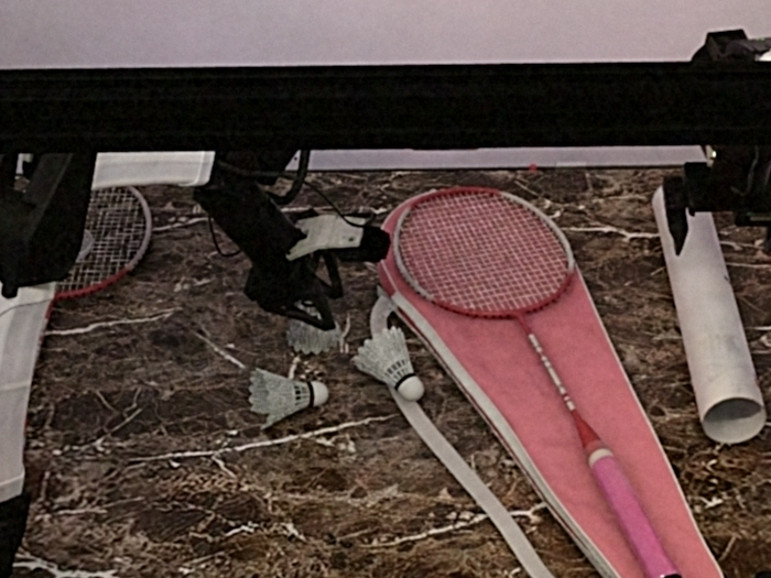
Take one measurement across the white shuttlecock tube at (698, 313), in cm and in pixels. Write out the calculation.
Real span ≈ 6.5 cm
Endpoints: (678, 319), (736, 304)
Apparent span = sqrt((736 - 678)^2 + (319 - 304)^2) = 60 px
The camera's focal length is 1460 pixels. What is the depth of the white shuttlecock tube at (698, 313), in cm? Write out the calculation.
Distance from the camera = focal length * real span / apparent span = 1460 * 6.5 / 60 = 158.2 cm
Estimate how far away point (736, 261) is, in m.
1.745
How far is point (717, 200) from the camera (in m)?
1.460
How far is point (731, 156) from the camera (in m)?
1.413
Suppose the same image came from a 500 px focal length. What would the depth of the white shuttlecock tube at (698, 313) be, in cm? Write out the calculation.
Distance from the camera = focal length * real span / apparent span = 500 * 6.5 / 60 = 54.2 cm
